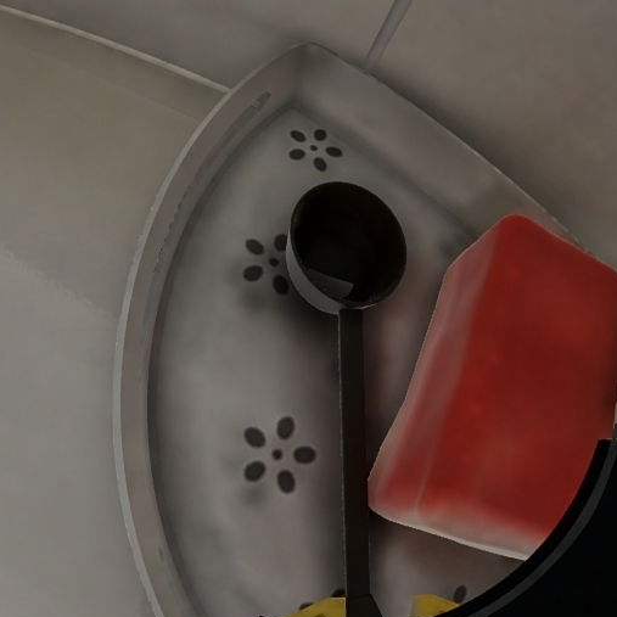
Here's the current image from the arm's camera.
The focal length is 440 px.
I need to know if the black long scoop at pixel (319, 237) is closer than 7 cm to the camera. Answer yes or no.
=> no
what is distance of pixel (603, 123) to the camera
Answer in cm.
=> 13.0
Depth to pixel (41, 469), please. Answer in cm.
=> 13.0
Between pixel (62, 375) and pixel (583, 365), what's closest to the camera?
=> pixel (583, 365)
Camera-to-pixel (410, 576) range (cm)?
=> 13.2
Between the black long scoop at pixel (319, 237) and pixel (410, 576), what's the distance (cm)?
=> 12.9
Checking: how far is pixel (262, 360) from my camera right now (cm)?
=> 14.4
Pixel (62, 375) to pixel (41, 469), how far (cm)?
=> 3.5
